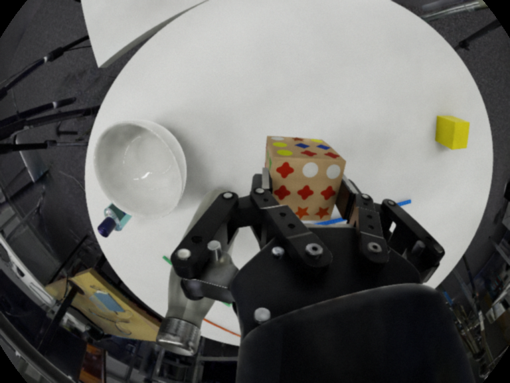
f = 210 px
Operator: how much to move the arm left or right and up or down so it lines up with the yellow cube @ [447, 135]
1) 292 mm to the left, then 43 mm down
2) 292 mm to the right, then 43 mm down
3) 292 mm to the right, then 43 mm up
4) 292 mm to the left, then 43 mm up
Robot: 3
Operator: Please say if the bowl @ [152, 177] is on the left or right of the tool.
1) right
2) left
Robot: 2
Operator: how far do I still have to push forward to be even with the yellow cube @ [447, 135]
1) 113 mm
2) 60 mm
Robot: 1
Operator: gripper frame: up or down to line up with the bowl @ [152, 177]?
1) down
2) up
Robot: 1
